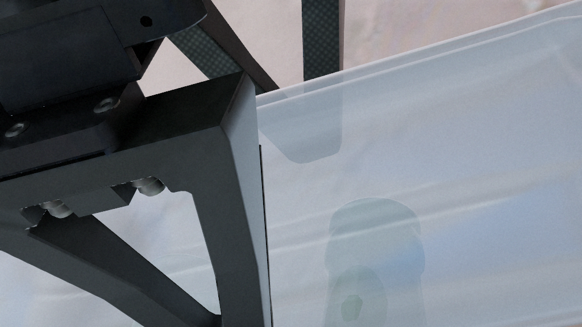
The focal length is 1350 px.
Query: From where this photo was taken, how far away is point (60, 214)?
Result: 27.1 centimeters
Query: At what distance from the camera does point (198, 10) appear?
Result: 25.2 centimeters
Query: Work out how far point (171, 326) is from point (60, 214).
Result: 4.2 centimeters
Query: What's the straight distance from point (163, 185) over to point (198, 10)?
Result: 3.6 centimeters
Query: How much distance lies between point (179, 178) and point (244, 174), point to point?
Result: 1.3 centimeters
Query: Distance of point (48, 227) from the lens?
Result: 28.0 centimeters
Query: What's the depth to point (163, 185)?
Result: 26.4 centimeters
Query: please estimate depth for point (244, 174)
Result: 26.0 centimeters
